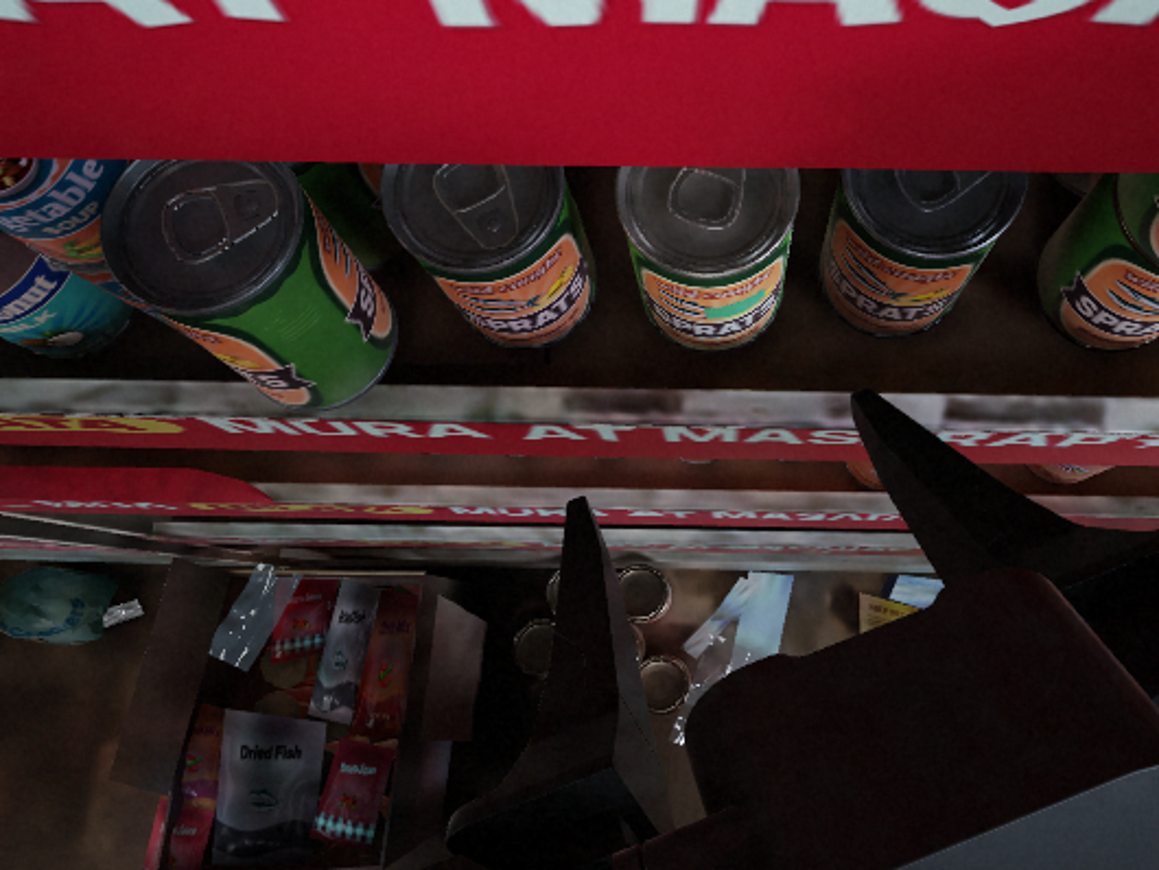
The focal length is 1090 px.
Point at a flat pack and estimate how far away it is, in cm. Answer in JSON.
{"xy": [289, 761], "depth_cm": 109.2}
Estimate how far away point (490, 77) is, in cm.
12.9
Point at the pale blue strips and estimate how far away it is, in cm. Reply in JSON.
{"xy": [759, 626], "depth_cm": 128.9}
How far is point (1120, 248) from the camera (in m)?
0.322
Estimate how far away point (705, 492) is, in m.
0.641
